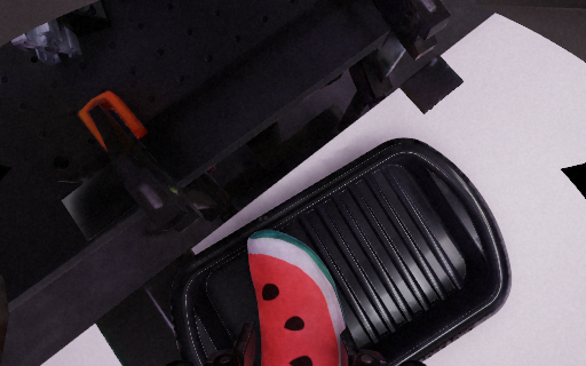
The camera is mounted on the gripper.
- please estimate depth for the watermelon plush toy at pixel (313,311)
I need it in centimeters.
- It's 14.0 cm away.
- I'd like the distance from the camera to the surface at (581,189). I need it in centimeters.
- Estimated at 1.2 cm.
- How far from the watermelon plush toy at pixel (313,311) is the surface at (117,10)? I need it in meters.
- Just about 0.249 m.
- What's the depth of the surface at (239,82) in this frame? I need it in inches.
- It's 7.6 in away.
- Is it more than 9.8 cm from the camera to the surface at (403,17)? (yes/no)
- Yes
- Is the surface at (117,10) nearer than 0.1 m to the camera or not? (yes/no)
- No
